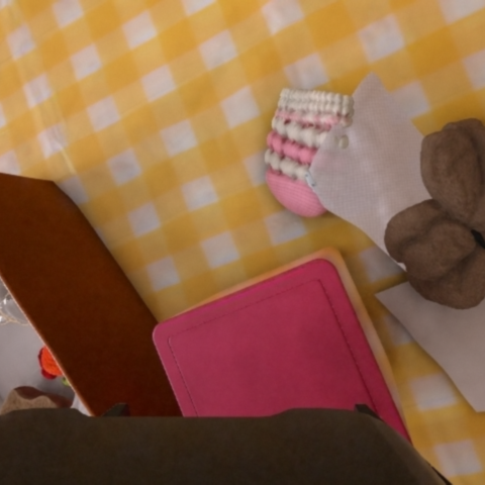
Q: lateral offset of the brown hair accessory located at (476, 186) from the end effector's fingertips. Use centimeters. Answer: right 14.2 centimeters
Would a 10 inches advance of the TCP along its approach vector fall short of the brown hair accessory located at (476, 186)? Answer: nope
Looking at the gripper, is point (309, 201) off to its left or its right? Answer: right
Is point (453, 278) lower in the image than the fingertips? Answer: nope
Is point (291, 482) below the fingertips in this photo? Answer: yep
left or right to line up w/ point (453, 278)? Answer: right
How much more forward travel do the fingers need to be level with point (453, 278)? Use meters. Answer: 0.096 meters
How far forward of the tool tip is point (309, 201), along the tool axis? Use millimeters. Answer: 141 millimeters
